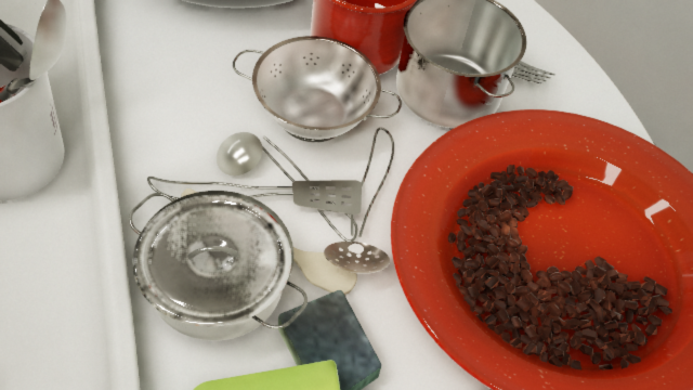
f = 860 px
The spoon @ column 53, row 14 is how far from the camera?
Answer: 48.3 centimetres
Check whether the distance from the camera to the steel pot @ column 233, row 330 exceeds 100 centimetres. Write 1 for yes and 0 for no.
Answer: 0
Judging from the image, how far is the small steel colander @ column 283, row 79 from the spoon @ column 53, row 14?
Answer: 23.3 centimetres
